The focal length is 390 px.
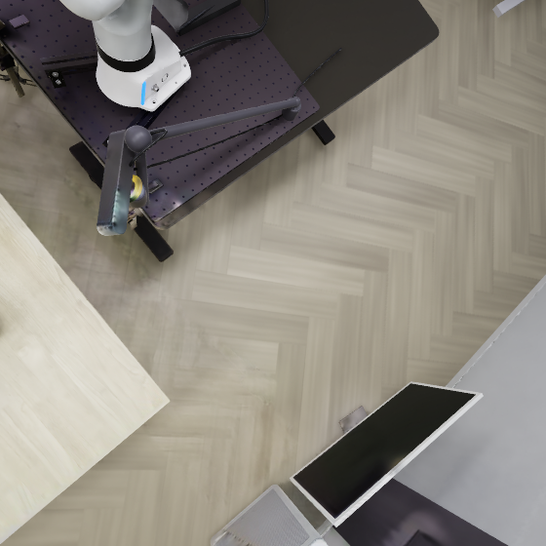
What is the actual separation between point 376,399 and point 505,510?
0.738m

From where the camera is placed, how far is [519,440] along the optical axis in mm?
1414

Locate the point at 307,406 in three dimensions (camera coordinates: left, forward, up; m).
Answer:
(-0.163, 1.790, -0.623)

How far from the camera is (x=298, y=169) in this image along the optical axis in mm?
1985

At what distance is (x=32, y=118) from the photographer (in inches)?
65.23

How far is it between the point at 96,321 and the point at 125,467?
884 mm

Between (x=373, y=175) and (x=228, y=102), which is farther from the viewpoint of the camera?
(x=373, y=175)

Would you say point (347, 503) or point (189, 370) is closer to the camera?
point (347, 503)

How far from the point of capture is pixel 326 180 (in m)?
2.021

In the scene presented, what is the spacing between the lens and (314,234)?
194.9 cm

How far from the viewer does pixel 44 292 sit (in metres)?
0.939

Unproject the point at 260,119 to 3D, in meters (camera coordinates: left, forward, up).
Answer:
(0.033, 1.096, 0.429)

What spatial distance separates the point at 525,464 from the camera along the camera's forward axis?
1309 mm

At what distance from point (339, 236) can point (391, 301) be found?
439mm

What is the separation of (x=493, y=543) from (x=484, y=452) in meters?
0.379

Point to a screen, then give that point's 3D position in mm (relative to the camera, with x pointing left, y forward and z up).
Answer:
(367, 442), at (-375, 1513, -673)

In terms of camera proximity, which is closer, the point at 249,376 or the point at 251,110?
the point at 251,110

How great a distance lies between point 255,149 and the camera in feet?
3.534
